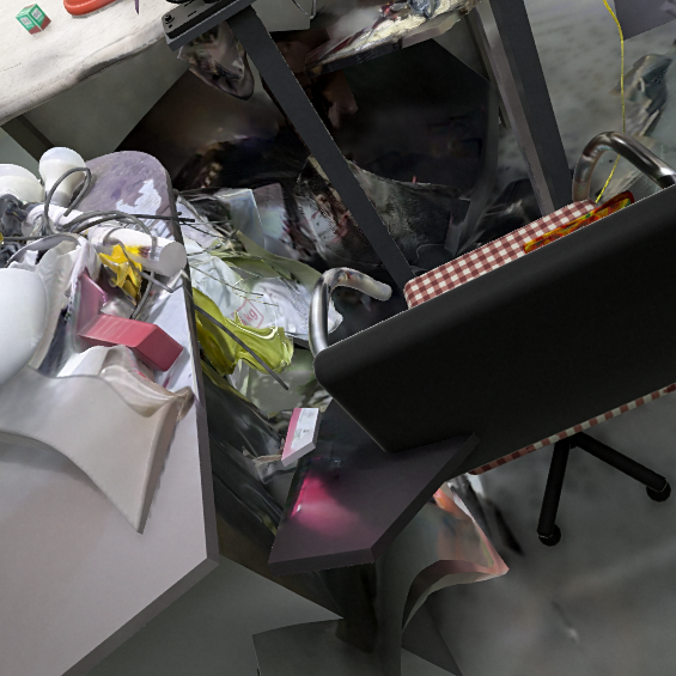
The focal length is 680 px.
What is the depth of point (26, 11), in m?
1.20
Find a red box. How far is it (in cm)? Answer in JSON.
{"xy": [152, 341], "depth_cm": 63.9}
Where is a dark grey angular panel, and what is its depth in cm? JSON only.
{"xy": [334, 497], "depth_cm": 69.2}
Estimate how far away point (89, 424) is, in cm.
59.9
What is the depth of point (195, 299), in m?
1.24
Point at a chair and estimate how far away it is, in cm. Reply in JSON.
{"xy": [403, 383], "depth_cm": 64.7}
